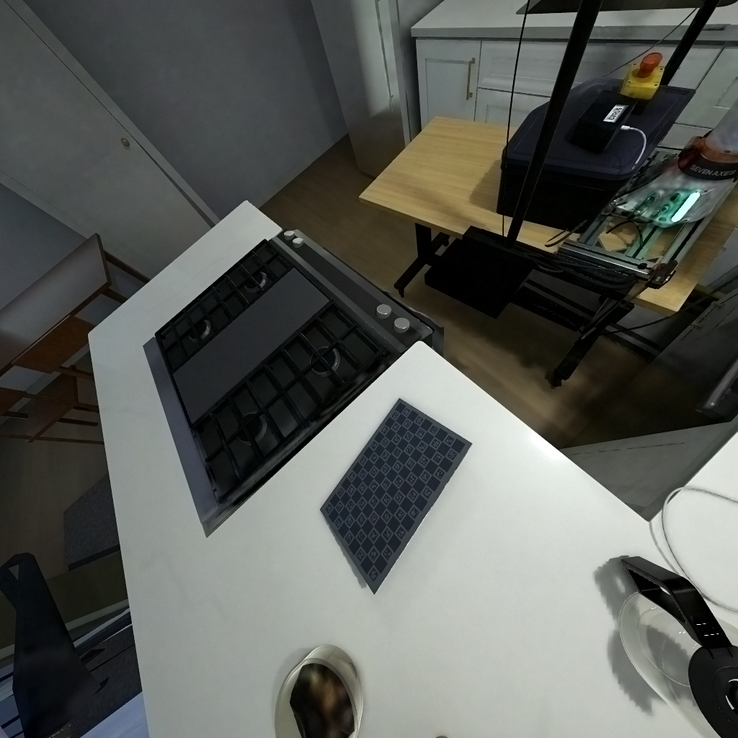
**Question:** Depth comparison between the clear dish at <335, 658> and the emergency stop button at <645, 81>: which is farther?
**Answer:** emergency stop button

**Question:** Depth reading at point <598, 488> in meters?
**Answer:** 0.415

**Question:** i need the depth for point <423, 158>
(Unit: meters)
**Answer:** 1.128

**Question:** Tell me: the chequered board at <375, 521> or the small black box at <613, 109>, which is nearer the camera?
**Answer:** chequered board

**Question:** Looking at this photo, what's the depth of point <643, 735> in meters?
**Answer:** 0.314

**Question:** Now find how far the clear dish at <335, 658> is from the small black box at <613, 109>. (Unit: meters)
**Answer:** 1.368

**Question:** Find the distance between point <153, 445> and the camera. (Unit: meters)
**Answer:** 0.733

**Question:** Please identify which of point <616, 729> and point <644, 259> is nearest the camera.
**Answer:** point <616, 729>

